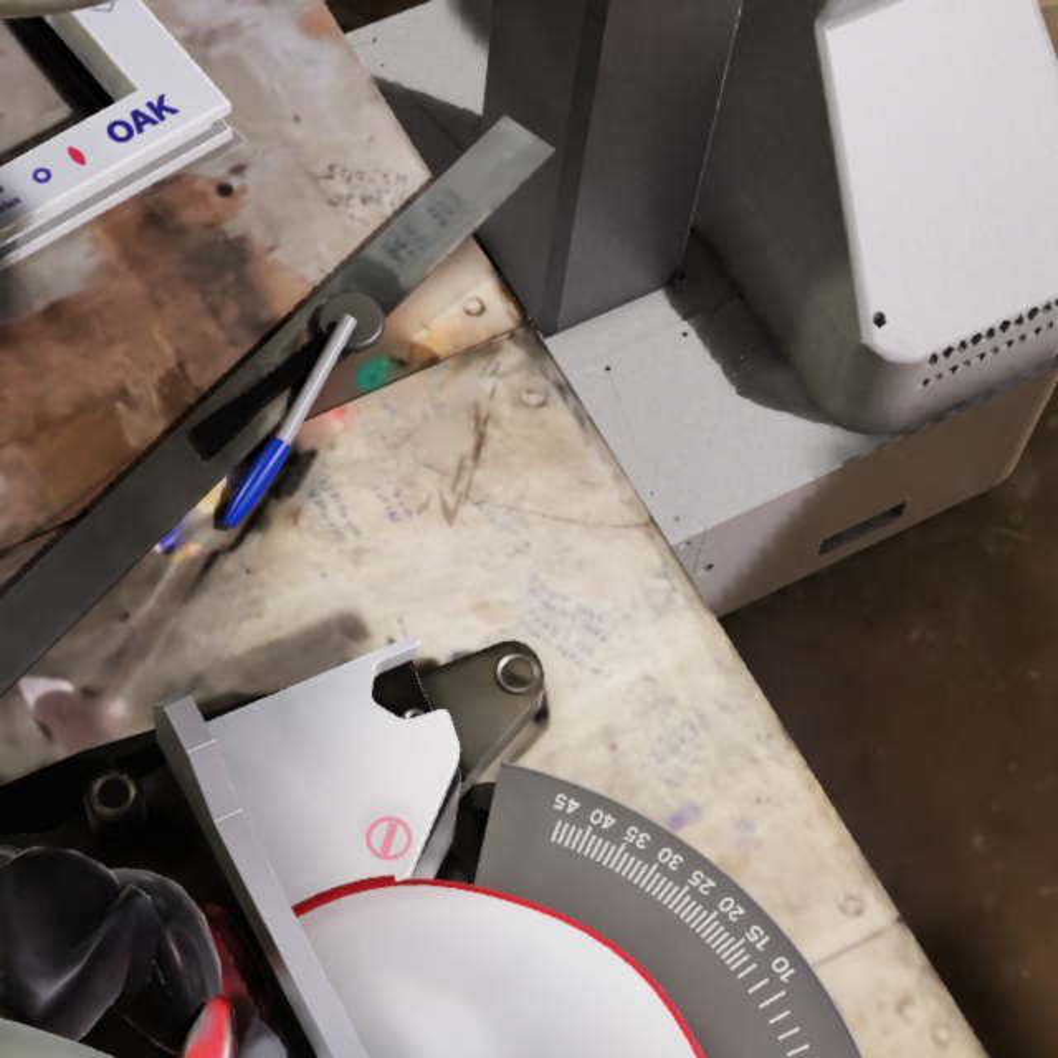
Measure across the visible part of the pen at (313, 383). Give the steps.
Actual span ~ 7.1 cm
Edge pixels: (282, 440), (351, 315)
Apparent span = sqrt((351 - 282)**2 + (440 - 315)**2) = 143 px
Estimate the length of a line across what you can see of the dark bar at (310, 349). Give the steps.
Actual span ~ 11.4 cm
Edge pixels: (191, 432), (378, 303)
Apparent span = sqrt((378 - 191)**2 + (432 - 303)**2) = 227 px
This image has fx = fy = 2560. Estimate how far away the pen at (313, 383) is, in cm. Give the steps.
Distance from the camera = focal length * actual span / apparent span = 2560 * 7.1 / 143 = 127.1 cm
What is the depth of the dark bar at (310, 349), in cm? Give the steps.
Distance from the camera = focal length * actual span / apparent span = 2560 * 11.4 / 227 = 128.6 cm
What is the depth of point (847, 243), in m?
1.75
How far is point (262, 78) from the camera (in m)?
1.34
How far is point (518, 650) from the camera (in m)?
1.18
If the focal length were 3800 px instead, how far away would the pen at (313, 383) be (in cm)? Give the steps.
Distance from the camera = focal length * actual span / apparent span = 3800 * 7.1 / 143 = 188.7 cm
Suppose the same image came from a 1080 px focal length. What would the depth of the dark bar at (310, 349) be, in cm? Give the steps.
Distance from the camera = focal length * actual span / apparent span = 1080 * 11.4 / 227 = 54.2 cm
